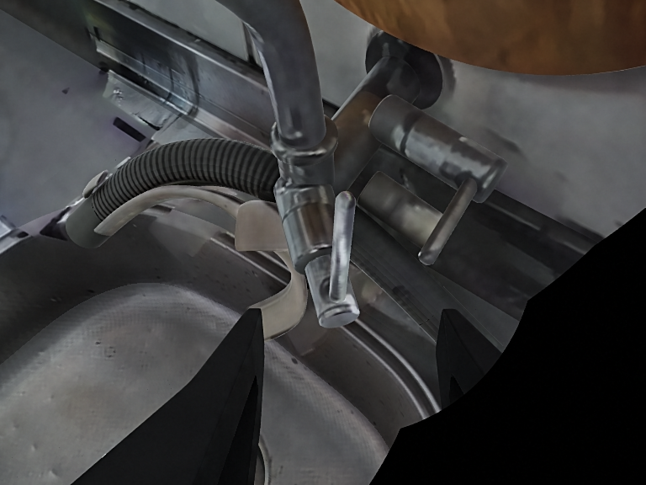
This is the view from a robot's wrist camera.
Is the pointing axis of your fingers within 0.48 inches of the chrome tap handle seen at (x=334, y=268)? Answer: No.
Is the pointing axis of your fingers within 2 inches of the spot at pixel (x=612, y=165)? Answer: No.
Is the pointing axis of your fingers within 2 inches of the spot at pixel (x=245, y=99)? Answer: No.
Is the pointing axis of your fingers within 1.2 inches of the spot at pixel (x=465, y=82)? Answer: No.
Would a 5.5 inches advance of the TCP along its approach vector fall short of the spot at pixel (x=245, y=99)? Answer: Yes.
Distance from the jaw tips to the chrome tap handle seen at (x=334, y=268) along the approach axis? Answer in inches. Just the number. Answer: 2.3
What is the projected distance from the fingertips to the spot at pixel (x=465, y=82) along the approach direction? Answer in inches. Just the number. Answer: 6.6
Depth estimate for the spot at pixel (x=612, y=165), please. Answer in inches. Just the number. Answer: 9.8
